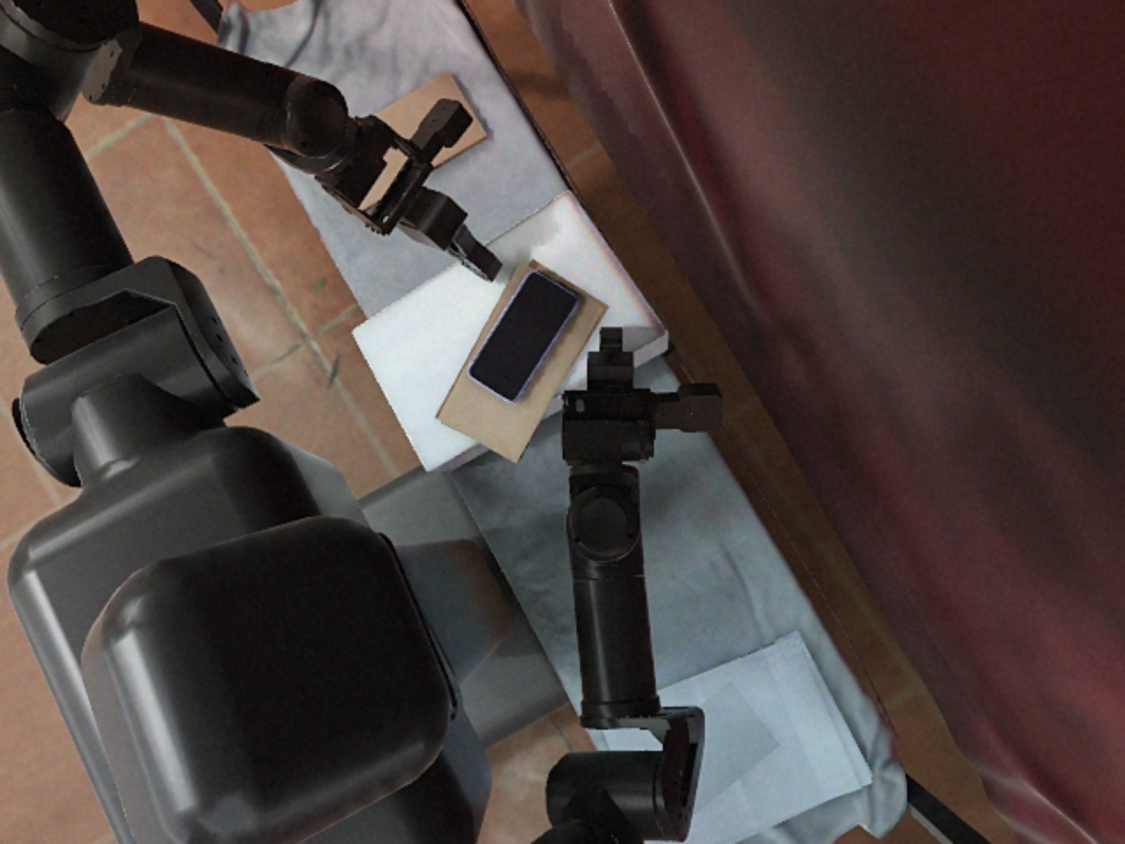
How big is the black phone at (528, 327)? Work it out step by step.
Physical size ≈ 16.3 cm
Endpoints: (489, 390), (557, 283)
Size in pixels = √((557 − 489)² + (390 − 283)²) = 127 px
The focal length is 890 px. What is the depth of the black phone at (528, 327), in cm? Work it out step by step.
Distance = focal length × physical size ÷ size in pixels = 890 × 16.3 ÷ 127 = 114.2 cm
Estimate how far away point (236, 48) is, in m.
1.348
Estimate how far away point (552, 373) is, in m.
1.151
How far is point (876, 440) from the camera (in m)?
1.246
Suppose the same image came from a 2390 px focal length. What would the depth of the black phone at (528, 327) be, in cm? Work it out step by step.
Distance = focal length × physical size ÷ size in pixels = 2390 × 16.3 ÷ 127 = 306.7 cm
